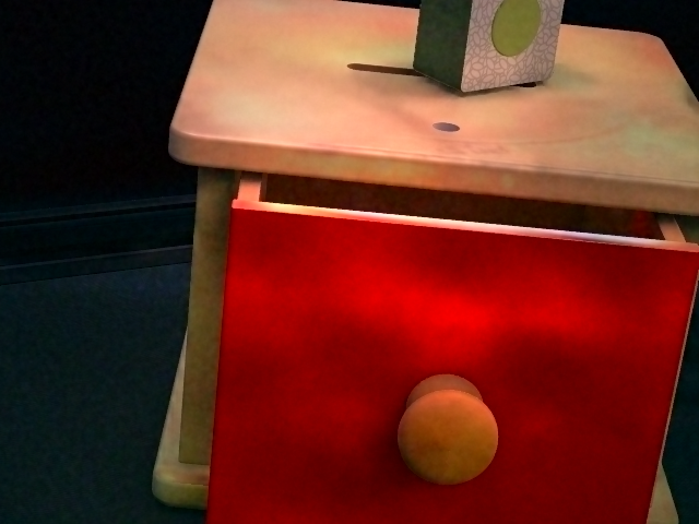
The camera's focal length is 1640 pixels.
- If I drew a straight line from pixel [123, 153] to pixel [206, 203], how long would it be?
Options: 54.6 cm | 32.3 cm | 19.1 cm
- 19.1 cm
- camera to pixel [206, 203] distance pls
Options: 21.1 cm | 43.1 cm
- 43.1 cm
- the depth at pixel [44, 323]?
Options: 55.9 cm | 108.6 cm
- 55.9 cm
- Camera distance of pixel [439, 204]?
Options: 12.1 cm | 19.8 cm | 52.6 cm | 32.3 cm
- 52.6 cm
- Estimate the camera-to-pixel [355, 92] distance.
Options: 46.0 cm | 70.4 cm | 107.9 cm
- 46.0 cm
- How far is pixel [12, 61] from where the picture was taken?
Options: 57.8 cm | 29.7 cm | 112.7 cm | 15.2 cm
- 57.8 cm
